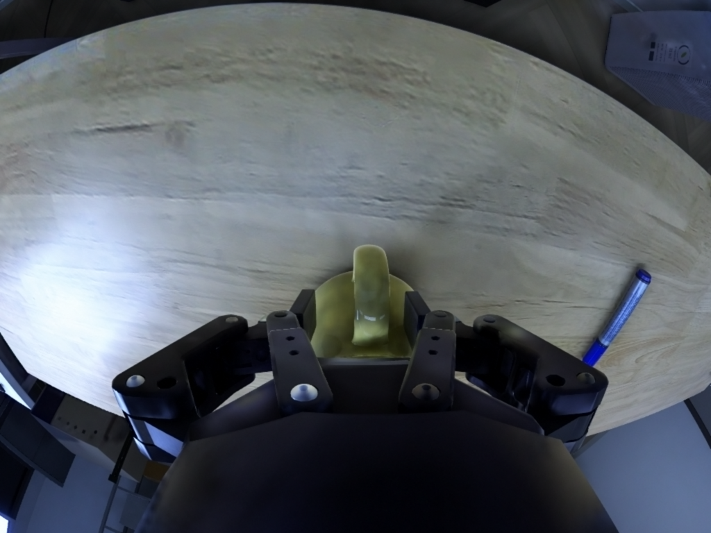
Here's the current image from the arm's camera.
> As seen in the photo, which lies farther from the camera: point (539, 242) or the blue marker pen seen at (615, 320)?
The blue marker pen seen at (615, 320) is deeper.
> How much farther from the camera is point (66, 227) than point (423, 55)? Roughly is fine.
Close to 5 centimeters.
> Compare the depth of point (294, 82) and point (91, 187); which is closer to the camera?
Point (294, 82), it seems.
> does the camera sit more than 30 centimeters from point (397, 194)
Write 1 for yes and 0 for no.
0
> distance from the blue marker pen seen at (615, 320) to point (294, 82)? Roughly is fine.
They're about 35 centimeters apart.
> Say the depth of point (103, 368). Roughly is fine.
I'd say 29 centimeters.
